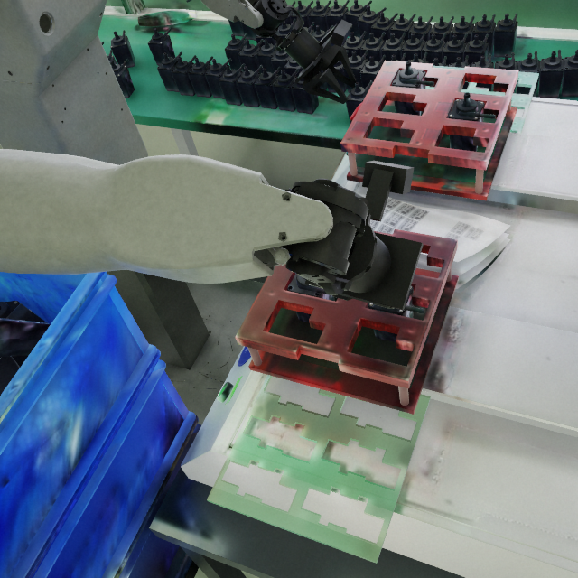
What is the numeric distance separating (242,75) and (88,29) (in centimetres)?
44.1

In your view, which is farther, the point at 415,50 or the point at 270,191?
the point at 415,50

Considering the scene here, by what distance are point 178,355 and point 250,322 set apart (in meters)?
0.930

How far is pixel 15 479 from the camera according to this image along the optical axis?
2.252 feet

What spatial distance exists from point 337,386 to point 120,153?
2.334 feet

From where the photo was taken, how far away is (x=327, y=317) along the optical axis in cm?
76.0

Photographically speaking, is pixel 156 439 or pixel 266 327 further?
pixel 156 439

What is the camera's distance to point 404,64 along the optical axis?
103.8cm

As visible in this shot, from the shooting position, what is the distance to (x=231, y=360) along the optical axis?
1.701m

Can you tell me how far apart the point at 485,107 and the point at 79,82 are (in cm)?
65.5

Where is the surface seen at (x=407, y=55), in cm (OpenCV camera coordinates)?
(25.1, -49.3, 142.8)

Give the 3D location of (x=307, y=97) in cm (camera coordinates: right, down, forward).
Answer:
(3.8, -39.9, 140.7)

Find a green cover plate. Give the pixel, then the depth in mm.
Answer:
(352,482), 746 mm

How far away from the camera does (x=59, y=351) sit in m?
0.705

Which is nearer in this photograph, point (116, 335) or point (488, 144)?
point (116, 335)

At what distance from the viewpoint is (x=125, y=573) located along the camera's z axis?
90.5 cm

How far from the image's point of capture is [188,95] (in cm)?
157.1

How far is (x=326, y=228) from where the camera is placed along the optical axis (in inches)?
19.48

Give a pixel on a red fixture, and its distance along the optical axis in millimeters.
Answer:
(450, 178), 955 millimeters
